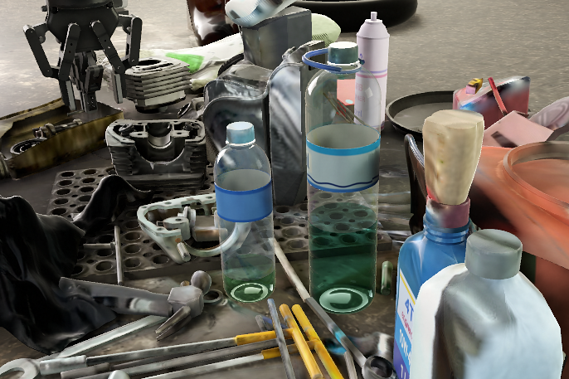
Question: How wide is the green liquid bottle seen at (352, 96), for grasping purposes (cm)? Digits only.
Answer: 7.6

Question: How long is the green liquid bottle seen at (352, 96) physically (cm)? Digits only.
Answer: 27.8

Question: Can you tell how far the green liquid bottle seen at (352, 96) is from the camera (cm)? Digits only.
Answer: 70.0

